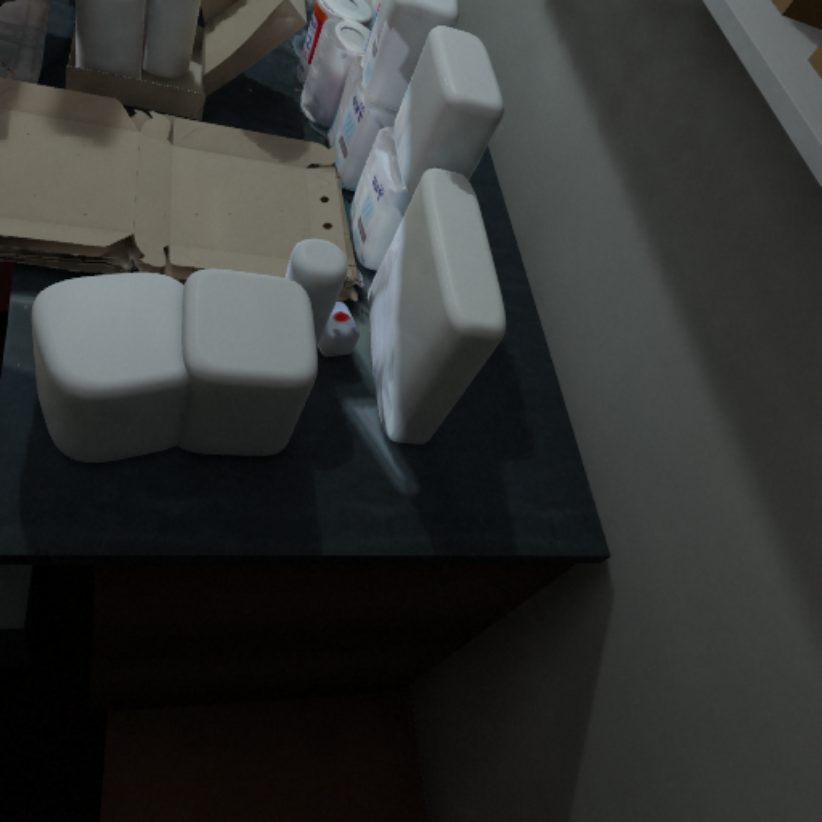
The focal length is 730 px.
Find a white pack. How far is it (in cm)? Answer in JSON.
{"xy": [437, 103], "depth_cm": 108.9}
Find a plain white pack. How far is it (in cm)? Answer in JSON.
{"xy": [456, 334], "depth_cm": 95.3}
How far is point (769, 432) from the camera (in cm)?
95.2
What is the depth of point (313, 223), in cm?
131.6
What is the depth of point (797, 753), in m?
0.880
